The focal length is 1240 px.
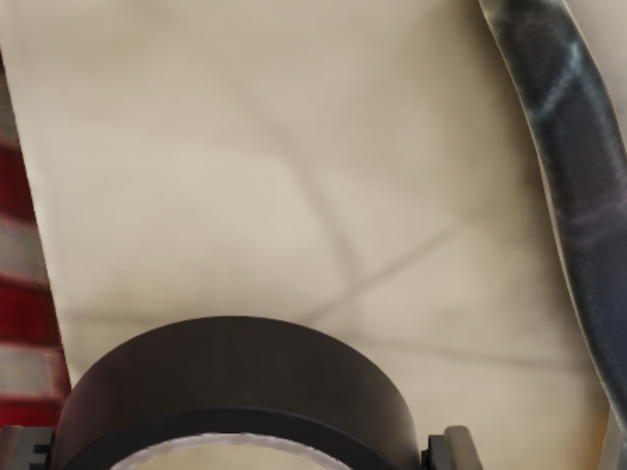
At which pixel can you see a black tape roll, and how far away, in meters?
[177,390], 0.149 meters

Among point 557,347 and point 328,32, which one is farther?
point 557,347

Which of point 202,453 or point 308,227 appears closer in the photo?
point 308,227

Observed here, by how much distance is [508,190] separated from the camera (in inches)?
7.05

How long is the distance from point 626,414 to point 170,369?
0.074 m

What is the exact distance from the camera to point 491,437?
209mm

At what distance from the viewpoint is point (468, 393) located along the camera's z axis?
202mm

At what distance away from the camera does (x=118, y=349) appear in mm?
162

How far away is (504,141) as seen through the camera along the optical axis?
0.571 ft

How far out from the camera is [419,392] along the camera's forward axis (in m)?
0.201

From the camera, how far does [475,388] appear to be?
202 millimetres

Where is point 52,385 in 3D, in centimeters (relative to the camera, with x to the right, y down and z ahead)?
(-4.7, 2.7, 22.2)

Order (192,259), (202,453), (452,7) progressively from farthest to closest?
(202,453), (192,259), (452,7)

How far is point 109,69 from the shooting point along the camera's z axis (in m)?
0.163

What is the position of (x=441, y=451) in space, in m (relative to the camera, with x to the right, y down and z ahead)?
(0.017, 0.028, 0.162)

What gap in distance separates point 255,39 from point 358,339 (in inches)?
2.14

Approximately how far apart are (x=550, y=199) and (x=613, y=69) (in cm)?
2.0
